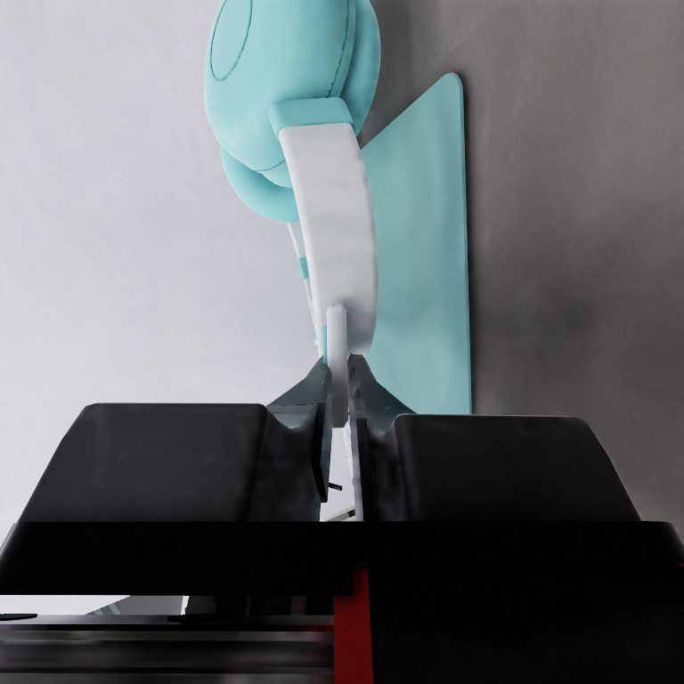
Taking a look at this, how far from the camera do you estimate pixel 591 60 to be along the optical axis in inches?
3.08

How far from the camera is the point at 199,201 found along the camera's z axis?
1.246 feet

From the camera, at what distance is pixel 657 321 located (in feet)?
0.26

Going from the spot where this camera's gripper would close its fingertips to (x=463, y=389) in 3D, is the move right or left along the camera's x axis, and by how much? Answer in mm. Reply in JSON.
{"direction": "right", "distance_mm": 63}

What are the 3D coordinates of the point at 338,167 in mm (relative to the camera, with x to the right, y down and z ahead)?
(-1, -63, 112)

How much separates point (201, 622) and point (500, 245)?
133mm

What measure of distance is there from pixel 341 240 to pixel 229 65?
8.3 cm

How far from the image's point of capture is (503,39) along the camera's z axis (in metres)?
0.10

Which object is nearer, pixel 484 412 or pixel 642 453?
pixel 642 453

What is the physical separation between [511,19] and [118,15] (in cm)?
41.5

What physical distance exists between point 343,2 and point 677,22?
0.10 meters

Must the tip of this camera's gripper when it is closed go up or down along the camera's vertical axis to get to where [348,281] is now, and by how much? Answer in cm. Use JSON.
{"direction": "up", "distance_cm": 2.8}

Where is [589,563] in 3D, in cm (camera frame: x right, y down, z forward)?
(1.9, 1.7, 2.4)

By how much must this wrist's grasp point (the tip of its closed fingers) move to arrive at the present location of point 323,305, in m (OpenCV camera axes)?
(-0.006, -0.019, -0.014)

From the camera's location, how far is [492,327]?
0.13m

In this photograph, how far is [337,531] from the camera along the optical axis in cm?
2.6

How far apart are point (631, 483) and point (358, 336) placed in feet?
0.35

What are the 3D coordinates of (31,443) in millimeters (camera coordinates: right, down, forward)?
(-405, 132, 404)

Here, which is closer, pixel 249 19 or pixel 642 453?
pixel 642 453

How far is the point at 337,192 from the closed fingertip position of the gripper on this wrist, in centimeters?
6.6

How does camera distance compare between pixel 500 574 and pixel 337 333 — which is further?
pixel 337 333

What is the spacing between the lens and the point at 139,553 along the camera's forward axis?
0.03m

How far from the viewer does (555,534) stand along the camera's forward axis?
0.03 meters

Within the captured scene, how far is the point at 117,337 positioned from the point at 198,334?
9.5cm

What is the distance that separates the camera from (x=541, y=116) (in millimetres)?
93

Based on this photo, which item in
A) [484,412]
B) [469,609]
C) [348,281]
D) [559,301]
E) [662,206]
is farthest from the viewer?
[484,412]

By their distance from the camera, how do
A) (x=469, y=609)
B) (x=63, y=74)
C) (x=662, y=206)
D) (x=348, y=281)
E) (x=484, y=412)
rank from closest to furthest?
(x=469, y=609)
(x=662, y=206)
(x=348, y=281)
(x=484, y=412)
(x=63, y=74)
